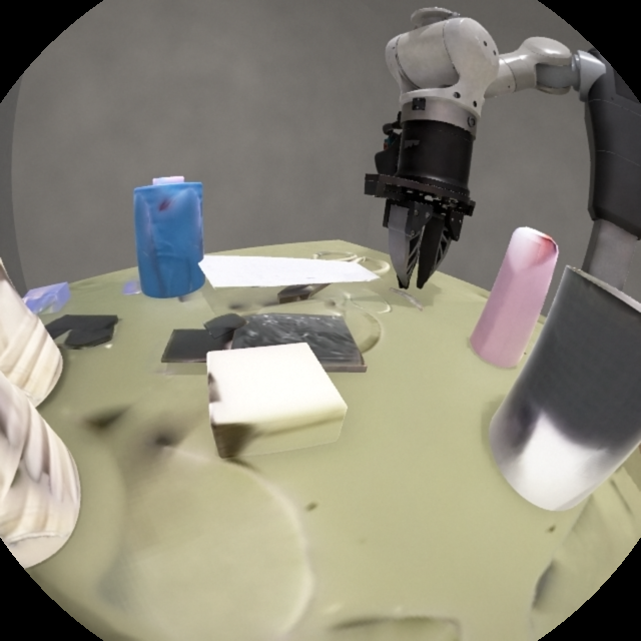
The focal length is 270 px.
(1) Which lies at a shorter distance from the camera: the white block @ (265, 402) or the pink thread spool @ (490, 334)? Tell me briefly.
Solution: The white block is the nearer one.
(2) Which lies at a shorter distance from the camera: the spot at pixel (222, 401) or the purple box @ (44, 301)? Tell me briefly.
Solution: The spot at pixel (222, 401) is the nearer one.
(3) Which lies at a shorter distance from the camera: the black scraps @ (77, 331) or the spot at pixel (541, 477)? Tell me briefly.
Solution: The spot at pixel (541, 477) is the nearer one.
